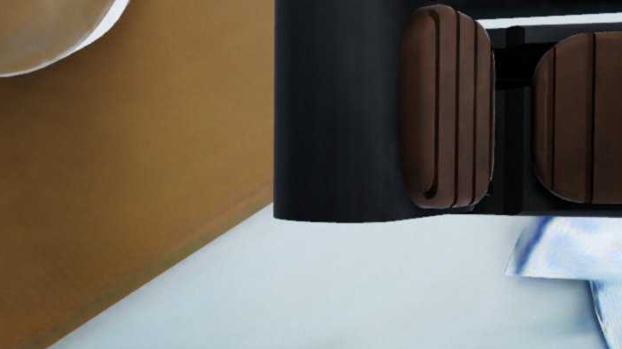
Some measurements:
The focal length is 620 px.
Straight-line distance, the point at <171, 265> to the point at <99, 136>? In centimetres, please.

I get 6.2 centimetres.

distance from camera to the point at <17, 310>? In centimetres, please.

Somewhere near 25.4 centimetres.

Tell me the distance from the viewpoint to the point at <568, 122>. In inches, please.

About 2.6 inches.

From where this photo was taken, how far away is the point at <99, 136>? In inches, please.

I'd say 9.6 inches.

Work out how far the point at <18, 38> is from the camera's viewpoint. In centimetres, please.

Looks like 13.6 centimetres.

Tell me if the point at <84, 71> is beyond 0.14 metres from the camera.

yes

